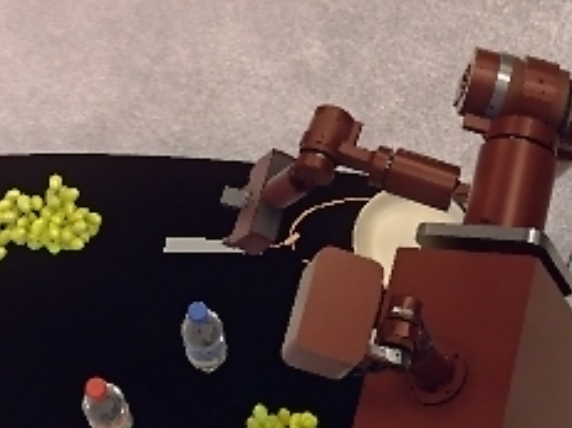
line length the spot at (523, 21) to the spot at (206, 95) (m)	0.7
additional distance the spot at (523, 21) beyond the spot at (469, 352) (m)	1.6
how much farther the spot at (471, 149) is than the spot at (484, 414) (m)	1.6
